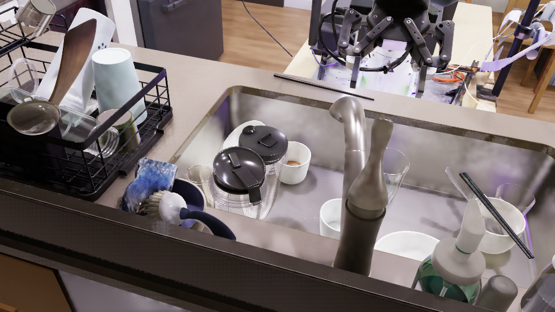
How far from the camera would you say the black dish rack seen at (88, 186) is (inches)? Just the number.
29.1

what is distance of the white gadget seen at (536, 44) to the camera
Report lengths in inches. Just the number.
47.4

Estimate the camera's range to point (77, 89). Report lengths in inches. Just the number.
31.2

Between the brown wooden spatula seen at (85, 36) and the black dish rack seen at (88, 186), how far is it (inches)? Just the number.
10.5

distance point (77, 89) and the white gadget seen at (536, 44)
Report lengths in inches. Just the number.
46.0

